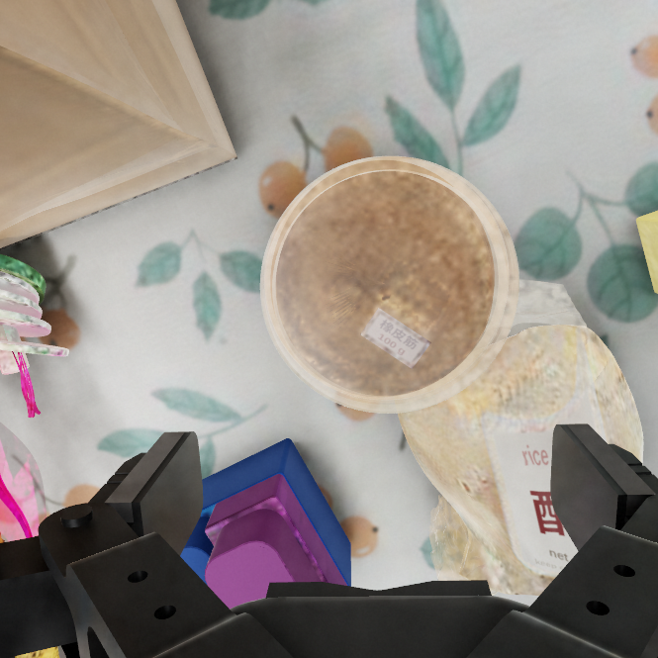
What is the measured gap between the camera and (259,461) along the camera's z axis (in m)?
0.263

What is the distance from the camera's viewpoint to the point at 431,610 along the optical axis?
77 mm

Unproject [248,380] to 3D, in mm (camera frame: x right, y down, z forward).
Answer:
(-36, 23, 270)

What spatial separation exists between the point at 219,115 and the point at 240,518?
155 millimetres

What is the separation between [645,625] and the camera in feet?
0.210

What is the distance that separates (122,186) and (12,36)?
125 mm

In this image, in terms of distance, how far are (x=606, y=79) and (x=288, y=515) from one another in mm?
210

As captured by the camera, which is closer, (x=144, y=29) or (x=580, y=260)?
(x=144, y=29)

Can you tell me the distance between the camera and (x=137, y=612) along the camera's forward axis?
71mm

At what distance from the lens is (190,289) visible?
262mm

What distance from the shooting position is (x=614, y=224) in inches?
9.84

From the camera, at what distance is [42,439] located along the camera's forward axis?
0.279m

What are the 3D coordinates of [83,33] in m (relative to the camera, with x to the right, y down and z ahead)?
(-0.056, -0.068, 0.141)

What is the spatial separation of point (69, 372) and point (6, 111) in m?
0.184

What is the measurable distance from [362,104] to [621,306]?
5.48 inches

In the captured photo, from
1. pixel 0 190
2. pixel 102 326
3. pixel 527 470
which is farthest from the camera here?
pixel 102 326

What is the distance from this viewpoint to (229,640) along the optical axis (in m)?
0.062

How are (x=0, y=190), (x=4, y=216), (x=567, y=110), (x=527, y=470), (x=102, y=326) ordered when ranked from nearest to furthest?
1. (x=0, y=190)
2. (x=4, y=216)
3. (x=527, y=470)
4. (x=567, y=110)
5. (x=102, y=326)

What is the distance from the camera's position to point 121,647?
6.5 cm

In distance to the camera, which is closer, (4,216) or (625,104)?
(4,216)

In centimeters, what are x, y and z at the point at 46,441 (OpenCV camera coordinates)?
(-12.9, 5.2, 27.9)

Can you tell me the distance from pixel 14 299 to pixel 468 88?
194mm
